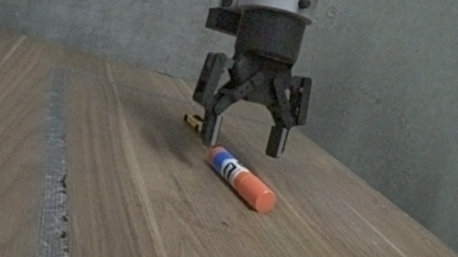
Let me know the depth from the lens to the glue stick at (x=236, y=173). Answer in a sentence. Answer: From where the picture was taken, the glue stick at (x=236, y=173) is about 20 inches away.
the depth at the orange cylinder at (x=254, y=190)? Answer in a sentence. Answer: The scene depth at the orange cylinder at (x=254, y=190) is 19 inches.
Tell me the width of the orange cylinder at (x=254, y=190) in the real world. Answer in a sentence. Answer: The orange cylinder at (x=254, y=190) measures 1 inch across.
